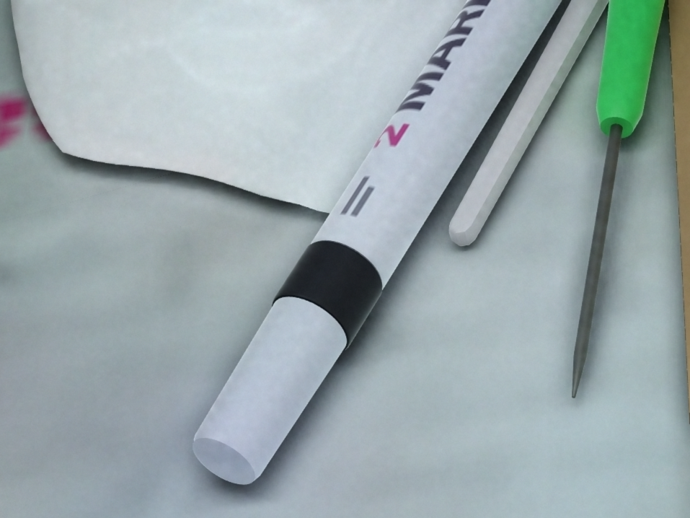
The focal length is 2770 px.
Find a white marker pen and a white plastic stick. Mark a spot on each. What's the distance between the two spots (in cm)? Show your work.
White marker pen: pixel (348, 252), depth ≈ 46.3 cm
White plastic stick: pixel (563, 60), depth ≈ 49.3 cm
Offset across the image ≈ 5.3 cm
Depth offset = 49.3 - 46.3 = 3.0 cm
Total distance = √(offset across the image² + depth offset²) = √(5.3² + 3.0²) = 6.1 cm
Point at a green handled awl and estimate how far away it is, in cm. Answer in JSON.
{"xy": [621, 108], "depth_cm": 47.5}
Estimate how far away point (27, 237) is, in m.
0.510
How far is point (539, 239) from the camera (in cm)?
47.2
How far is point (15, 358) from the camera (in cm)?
49.0
